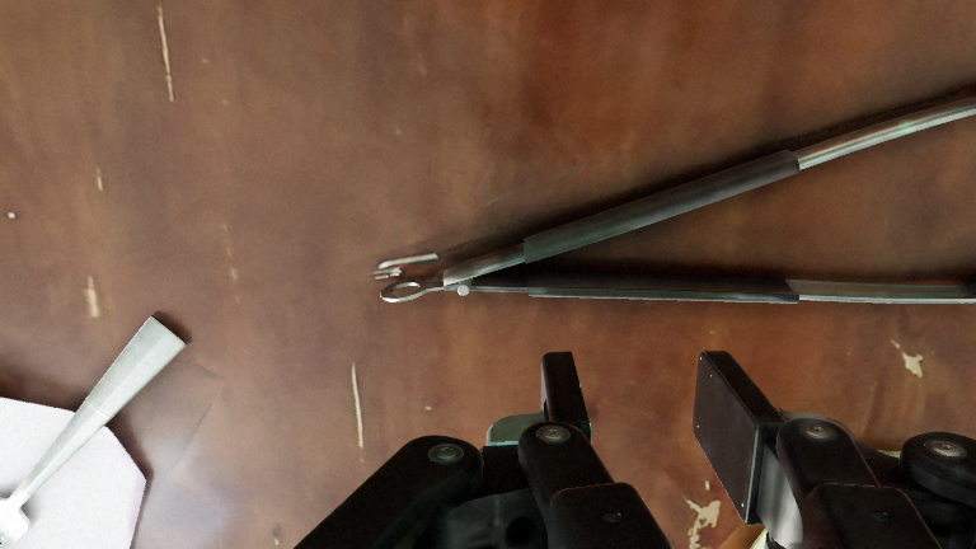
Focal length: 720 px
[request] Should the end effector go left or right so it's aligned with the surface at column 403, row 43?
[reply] Left, as far as I can tell.
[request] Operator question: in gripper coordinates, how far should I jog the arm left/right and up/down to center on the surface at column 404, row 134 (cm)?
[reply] To line the gripper up with the surface at column 404, row 134 in its own frame, it should move 6.9 centimeters to the left and 4.3 centimeters up.
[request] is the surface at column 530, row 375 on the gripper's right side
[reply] No.
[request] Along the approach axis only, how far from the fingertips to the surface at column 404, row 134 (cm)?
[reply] Around 15.2 centimeters forward.
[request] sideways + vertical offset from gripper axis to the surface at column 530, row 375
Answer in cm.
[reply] To line the gripper up with the surface at column 530, row 375 in its own frame, it should move 1.4 centimeters to the left and 7.0 centimeters down.
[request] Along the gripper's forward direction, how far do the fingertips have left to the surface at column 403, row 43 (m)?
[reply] About 0.149 meters.
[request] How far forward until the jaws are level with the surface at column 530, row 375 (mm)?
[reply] It's 158 millimeters.
